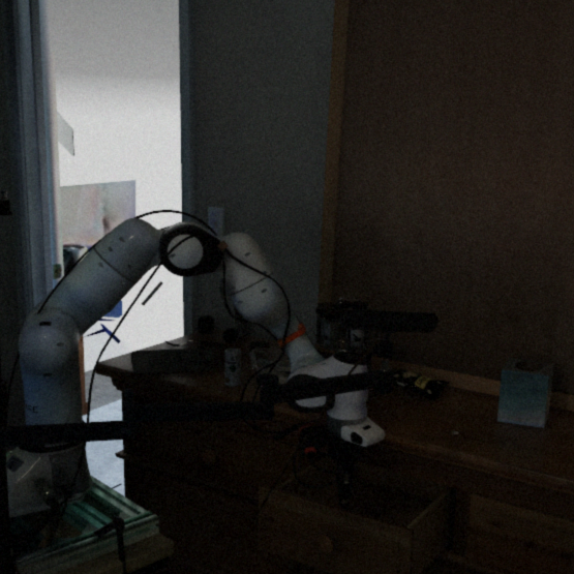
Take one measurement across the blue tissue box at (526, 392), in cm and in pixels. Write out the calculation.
Actual size ~ 12.5 cm
Opposite edges: (499, 389), (551, 395)
Size in the image = sqrt((551 - 499)**2 + (395 - 389)**2) = 52 px
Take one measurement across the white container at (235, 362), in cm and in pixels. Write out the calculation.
Actual size ~ 9.8 cm
Opposite edges: (232, 348), (232, 386)
Size in the image = 386 - 348 = 38 px
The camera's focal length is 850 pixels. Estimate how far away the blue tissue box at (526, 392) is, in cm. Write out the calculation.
Depth = focal length * actual size / size in the image = 850 * 12.5 / 52 = 204.3 cm
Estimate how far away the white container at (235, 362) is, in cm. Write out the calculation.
Depth = focal length * actual size / size in the image = 850 * 9.8 / 38 = 219.2 cm
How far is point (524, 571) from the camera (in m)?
1.848
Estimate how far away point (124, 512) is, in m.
1.705
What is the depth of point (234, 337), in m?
2.591
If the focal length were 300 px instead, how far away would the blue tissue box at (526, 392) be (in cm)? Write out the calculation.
Depth = focal length * actual size / size in the image = 300 * 12.5 / 52 = 72.1 cm
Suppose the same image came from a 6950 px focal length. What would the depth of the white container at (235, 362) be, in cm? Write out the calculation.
Depth = focal length * actual size / size in the image = 6950 * 9.8 / 38 = 1792.4 cm
